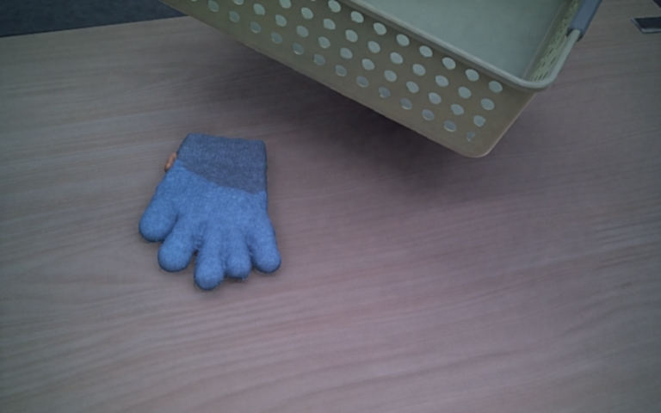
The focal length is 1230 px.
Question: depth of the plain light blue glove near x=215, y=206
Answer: Roughly 0.758 meters from the viewpoint.

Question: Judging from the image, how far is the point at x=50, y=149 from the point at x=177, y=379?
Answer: It's about 0.205 meters.

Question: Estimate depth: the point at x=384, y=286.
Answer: Roughly 0.751 meters.

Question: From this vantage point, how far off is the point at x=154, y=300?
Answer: Estimated at 0.714 meters.

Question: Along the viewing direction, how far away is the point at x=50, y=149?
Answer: 0.797 meters.

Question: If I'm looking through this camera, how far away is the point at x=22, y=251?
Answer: Somewhere near 0.727 meters.

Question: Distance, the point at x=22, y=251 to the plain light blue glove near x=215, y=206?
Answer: The distance is about 0.119 meters.

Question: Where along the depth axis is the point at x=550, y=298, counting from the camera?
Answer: 0.765 meters from the camera.

